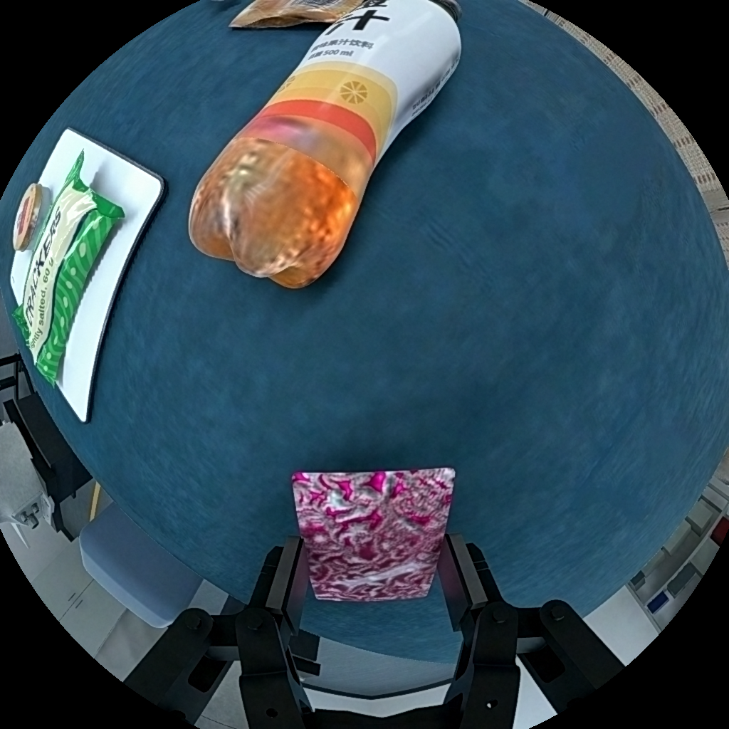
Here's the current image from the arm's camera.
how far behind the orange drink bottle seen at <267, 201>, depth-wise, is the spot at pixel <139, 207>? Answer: 5.1 cm
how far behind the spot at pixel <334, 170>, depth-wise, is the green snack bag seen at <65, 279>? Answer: 3.1 cm
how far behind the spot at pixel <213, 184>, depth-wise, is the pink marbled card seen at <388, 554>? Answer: 2.7 cm
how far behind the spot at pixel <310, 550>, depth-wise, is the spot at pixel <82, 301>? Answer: 4.2 cm
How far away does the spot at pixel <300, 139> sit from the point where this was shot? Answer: 6.4 cm
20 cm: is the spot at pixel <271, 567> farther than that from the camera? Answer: nope
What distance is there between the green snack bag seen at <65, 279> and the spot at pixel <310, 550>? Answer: 23.5 cm
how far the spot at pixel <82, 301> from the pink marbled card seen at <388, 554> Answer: 26.9 cm
